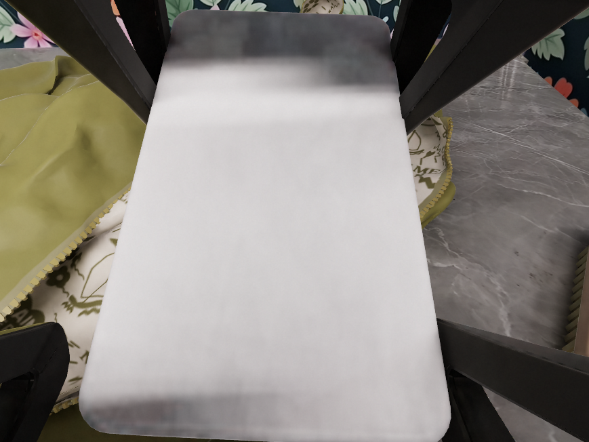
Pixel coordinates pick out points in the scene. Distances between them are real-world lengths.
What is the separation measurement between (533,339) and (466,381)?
221 millimetres

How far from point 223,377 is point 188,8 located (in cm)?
59.8

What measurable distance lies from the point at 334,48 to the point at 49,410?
13.9 cm

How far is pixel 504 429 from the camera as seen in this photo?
0.075 m

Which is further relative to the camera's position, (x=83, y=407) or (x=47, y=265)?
(x=47, y=265)

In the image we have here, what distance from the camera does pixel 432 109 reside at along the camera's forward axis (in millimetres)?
117

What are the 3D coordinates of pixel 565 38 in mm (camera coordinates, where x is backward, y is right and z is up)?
(-589, 380, 253)

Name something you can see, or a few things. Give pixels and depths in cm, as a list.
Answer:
- white box (261, 252): 9.3 cm

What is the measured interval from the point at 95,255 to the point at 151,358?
168 mm

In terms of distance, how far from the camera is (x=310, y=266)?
92 millimetres

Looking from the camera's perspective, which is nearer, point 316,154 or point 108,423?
point 108,423

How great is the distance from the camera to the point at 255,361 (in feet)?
0.258

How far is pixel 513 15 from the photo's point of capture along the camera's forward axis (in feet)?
0.270

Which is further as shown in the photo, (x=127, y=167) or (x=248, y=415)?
(x=127, y=167)

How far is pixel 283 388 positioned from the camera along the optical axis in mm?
76

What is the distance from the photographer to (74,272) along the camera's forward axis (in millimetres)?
222

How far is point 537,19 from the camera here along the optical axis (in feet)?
0.274

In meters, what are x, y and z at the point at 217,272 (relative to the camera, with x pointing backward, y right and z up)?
(-0.089, -0.019, -0.013)
